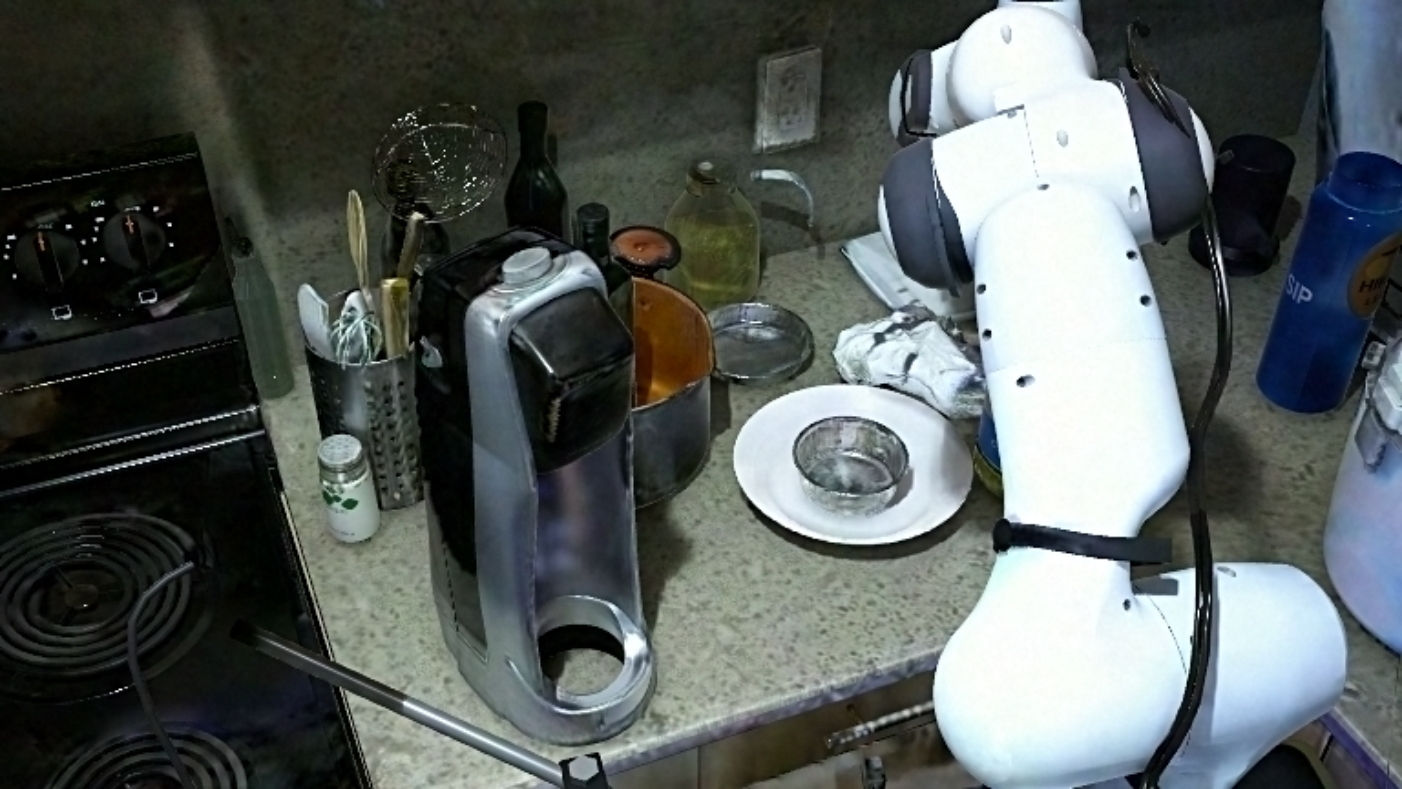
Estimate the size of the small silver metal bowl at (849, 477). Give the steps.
Real size ≈ 11.2 cm
Edges: (795, 465), (908, 465)
Apparent size = 908 - 795 = 113 px
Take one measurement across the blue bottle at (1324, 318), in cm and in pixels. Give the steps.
Real size ≈ 27.6 cm
Edges: (1295, 412), (1376, 153)
Apparent size = sqrt((1376 - 1295)^2 + (412 - 153)^2) = 271 px
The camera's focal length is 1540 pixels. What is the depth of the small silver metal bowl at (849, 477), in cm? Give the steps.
Distance from the camera = focal length * real size / apparent size = 1540 * 11.2 / 113 = 152.6 cm
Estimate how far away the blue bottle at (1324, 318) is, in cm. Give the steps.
Distance from the camera = focal length * real size / apparent size = 1540 * 27.6 / 271 = 156.8 cm
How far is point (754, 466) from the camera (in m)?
1.50
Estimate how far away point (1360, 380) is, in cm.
165.5
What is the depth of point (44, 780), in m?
1.19
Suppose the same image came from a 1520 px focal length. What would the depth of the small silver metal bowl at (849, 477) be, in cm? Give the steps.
Distance from the camera = focal length * real size / apparent size = 1520 * 11.2 / 113 = 150.7 cm
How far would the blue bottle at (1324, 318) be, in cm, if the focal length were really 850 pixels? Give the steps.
Distance from the camera = focal length * real size / apparent size = 850 * 27.6 / 271 = 86.6 cm
